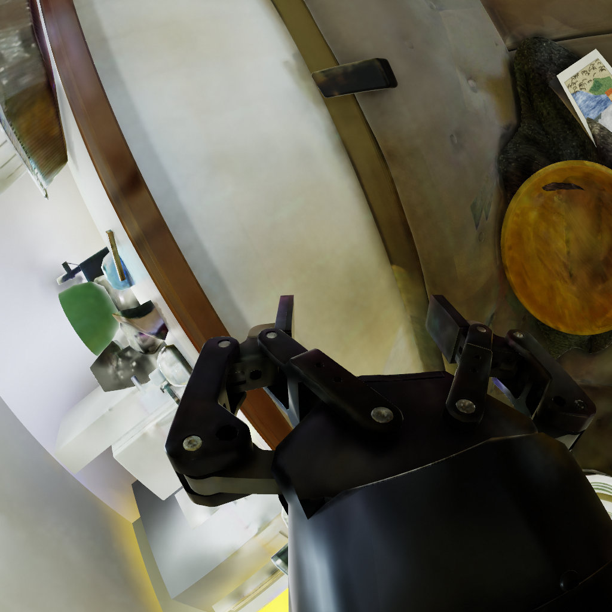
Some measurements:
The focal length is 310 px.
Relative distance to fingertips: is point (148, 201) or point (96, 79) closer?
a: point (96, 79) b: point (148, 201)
b
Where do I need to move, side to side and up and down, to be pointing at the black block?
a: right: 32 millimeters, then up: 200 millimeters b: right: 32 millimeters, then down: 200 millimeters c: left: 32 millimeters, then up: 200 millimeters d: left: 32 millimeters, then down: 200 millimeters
a
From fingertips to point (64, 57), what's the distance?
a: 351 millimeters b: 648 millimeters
a
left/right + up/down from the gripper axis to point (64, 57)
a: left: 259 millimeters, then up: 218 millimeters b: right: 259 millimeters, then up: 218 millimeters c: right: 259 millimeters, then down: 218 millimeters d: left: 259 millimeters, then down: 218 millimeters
a
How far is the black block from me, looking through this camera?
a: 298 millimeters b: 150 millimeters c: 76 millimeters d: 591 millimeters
a
